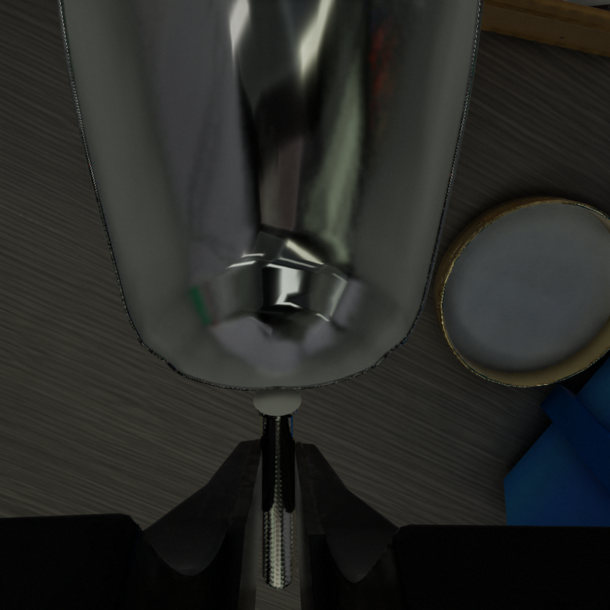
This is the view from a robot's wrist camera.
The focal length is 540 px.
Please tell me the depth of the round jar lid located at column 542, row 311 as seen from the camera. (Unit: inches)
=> approximately 9.7 inches
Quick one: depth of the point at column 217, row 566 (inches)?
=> approximately 2.8 inches
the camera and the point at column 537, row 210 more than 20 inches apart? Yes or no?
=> no
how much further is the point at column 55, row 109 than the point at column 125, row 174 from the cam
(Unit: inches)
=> approximately 4.7 inches
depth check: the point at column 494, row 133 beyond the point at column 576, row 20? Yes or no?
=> yes
